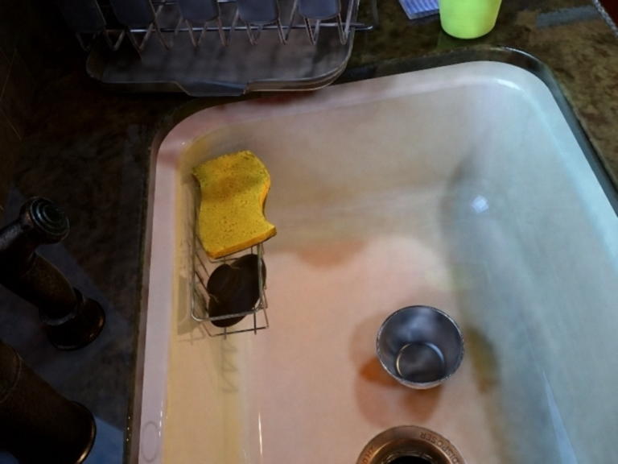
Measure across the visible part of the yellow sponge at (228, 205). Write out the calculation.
Physical span ≈ 6.9 cm
Opposite edges: (200, 209), (266, 200)
Span in the image = √((266 - 200)² + (209 - 200)²) = 67 px
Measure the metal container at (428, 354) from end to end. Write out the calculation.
Physical span ≈ 9.0 cm
Opposite edges: (390, 315), (450, 376)
Span in the image = √((450 - 390)² + (376 - 315)²) = 86 px
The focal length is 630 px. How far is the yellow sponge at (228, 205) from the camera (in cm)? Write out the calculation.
Depth = focal length · physical span / span in the image = 630 · 6.9 / 67 = 64.9 cm
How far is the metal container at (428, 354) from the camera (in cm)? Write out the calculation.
Depth = focal length · physical span / span in the image = 630 · 9.0 / 86 = 65.9 cm
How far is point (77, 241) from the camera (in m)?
0.570
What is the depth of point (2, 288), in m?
0.548
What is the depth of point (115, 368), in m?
0.486
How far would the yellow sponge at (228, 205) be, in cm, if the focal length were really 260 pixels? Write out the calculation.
Depth = focal length · physical span / span in the image = 260 · 6.9 / 67 = 26.8 cm
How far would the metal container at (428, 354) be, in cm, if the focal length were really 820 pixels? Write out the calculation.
Depth = focal length · physical span / span in the image = 820 · 9.0 / 86 = 85.8 cm
